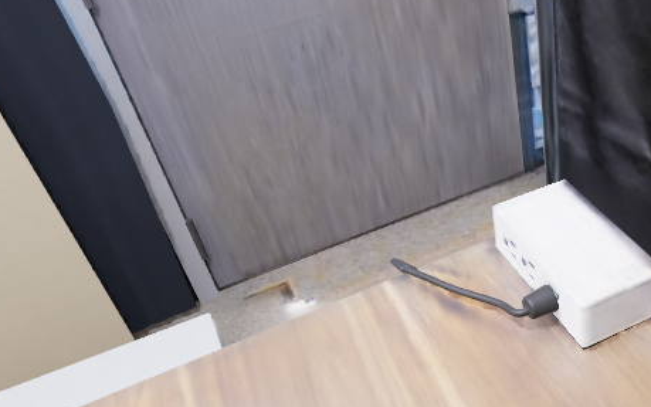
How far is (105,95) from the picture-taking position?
166.5cm

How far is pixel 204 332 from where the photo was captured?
1473 millimetres

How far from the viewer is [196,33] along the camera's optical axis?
1.70 meters

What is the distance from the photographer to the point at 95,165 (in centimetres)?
173.2

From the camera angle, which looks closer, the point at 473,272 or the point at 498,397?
the point at 498,397

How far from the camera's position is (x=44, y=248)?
1.77m

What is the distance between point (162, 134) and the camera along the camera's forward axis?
1.80 m

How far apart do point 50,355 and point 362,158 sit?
87.5cm

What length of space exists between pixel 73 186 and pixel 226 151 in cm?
33.4

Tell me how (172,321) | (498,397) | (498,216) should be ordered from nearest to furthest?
(498,397) < (498,216) < (172,321)

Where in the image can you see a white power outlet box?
[576, 254]

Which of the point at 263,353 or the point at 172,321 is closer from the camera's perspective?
the point at 263,353

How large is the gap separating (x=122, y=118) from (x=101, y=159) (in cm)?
9.9

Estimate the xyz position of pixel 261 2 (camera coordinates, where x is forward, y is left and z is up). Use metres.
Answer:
(1.701, 0.128, 0.437)

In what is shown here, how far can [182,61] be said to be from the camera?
1724mm

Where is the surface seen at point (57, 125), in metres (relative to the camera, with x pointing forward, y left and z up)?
(1.667, 0.526, 0.155)

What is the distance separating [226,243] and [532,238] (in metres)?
1.50

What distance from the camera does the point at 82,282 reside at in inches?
72.32
